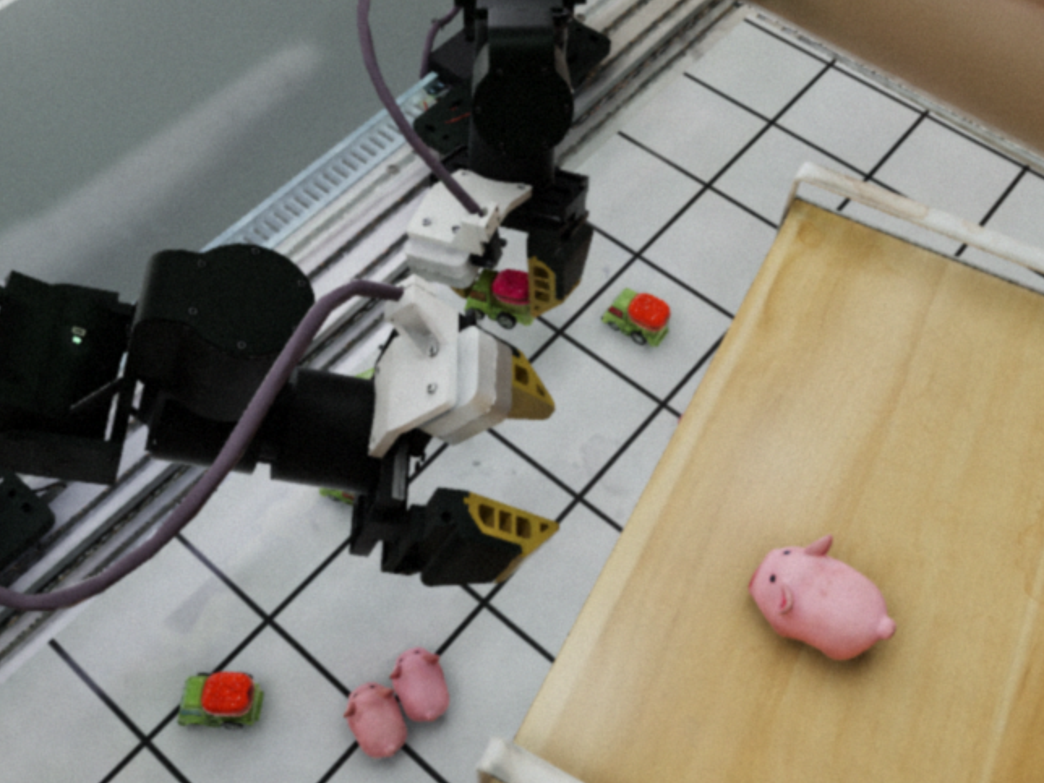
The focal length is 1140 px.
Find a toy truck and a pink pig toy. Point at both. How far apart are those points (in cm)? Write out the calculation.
Toy truck: pixel (208, 691), depth ≈ 68.5 cm
Pink pig toy: pixel (407, 676), depth ≈ 70.1 cm
Gap across the image ≈ 11.8 cm
Depth gap = 70.1 − 68.5 = 1.6 cm
Straight-line distance = √(gap across the image² + depth gap²) = √(11.8² + 1.6²) = 11.9 cm
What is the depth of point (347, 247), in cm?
94.1
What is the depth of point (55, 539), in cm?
78.6
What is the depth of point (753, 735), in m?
0.386
